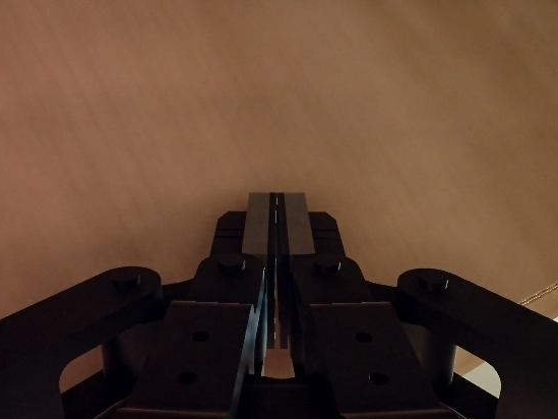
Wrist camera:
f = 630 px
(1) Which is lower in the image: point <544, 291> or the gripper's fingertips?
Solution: point <544, 291>
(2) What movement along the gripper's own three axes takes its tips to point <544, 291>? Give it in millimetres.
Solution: right 73 mm / down 20 mm / forward 10 mm
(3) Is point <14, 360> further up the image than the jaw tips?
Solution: no
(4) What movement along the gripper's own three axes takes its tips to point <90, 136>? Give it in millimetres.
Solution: left 51 mm / up 17 mm / forward 32 mm
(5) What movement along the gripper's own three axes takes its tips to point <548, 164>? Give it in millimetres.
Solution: right 80 mm / up 7 mm / forward 38 mm
